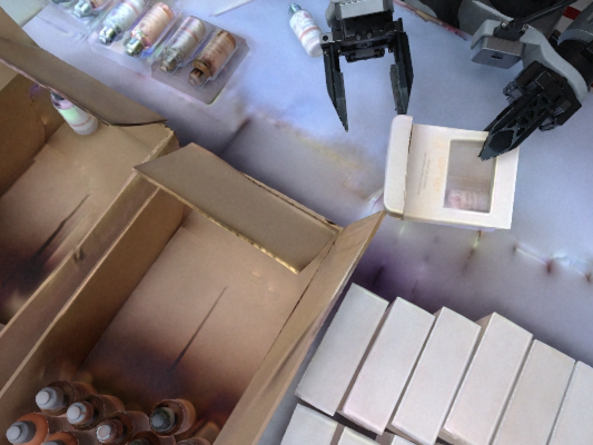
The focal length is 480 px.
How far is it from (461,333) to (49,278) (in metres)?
0.339

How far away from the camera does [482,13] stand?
2.179ft

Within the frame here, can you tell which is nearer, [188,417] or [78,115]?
[188,417]

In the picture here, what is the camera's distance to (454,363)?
1.238ft

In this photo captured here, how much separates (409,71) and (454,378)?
26.7 centimetres

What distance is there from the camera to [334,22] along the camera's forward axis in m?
0.437

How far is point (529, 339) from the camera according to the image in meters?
0.383

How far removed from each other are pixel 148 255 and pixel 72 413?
158mm

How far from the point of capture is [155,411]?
379 mm

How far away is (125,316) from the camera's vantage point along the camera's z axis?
1.571 ft

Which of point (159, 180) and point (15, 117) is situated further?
point (15, 117)

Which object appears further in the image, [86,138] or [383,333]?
[86,138]

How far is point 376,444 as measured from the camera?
0.356 metres

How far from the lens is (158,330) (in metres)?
0.473

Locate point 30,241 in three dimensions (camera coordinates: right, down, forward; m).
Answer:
(-0.277, 0.020, 0.508)

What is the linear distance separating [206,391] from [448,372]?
8.76 inches

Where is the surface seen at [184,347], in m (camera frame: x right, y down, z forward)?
(-0.108, 0.121, 0.467)
